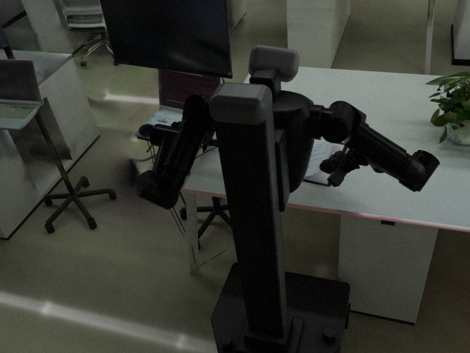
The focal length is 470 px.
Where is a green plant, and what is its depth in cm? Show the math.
Location: (456, 134)
Endpoints: (447, 74), (447, 137)
Size in pixels = 137 - 74 = 63 px
Physical size: about 29.1 cm
Depth = focal length * physical size / size in pixels = 470 * 29.1 / 63 = 217.1 cm
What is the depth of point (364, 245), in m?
2.050
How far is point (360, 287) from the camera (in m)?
2.241
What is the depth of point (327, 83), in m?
2.716
